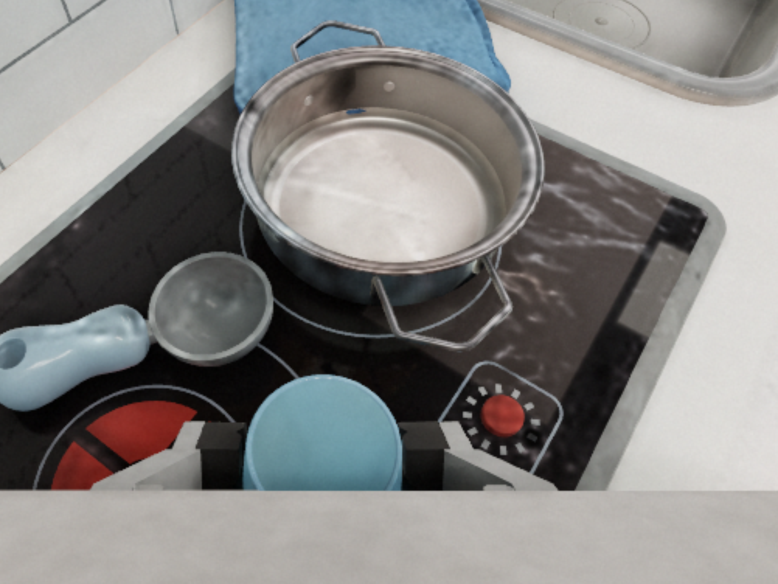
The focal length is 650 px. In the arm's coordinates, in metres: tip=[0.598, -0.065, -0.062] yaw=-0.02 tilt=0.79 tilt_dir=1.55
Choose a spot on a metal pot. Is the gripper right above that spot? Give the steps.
Metal pot: pixel (430, 160)
Where the gripper would land: (320, 477)
Offset right in the picture ≈ 0.042 m
Offset up in the picture ≈ 0.119 m
Picture right, in the arm's axes = (cos(yaw), sin(yaw)) = (cos(-0.02), sin(-0.02)) = (1.000, -0.020)
Picture up, in the arm's axes = (-sin(yaw), cos(yaw)) = (0.020, 1.000)
Move = offset right × picture right + offset up × picture up = 0.042 × (1.000, -0.020) + 0.119 × (0.020, 1.000) = (0.044, 0.118) m
Target = tip + move = (0.598, -0.065) + (0.044, 0.118) = (0.642, 0.053) m
Distance to move = √(0.044² + 0.118²) = 0.126 m
Lined up (within 0.02 m)? 0.126 ≥ 0.02, so no
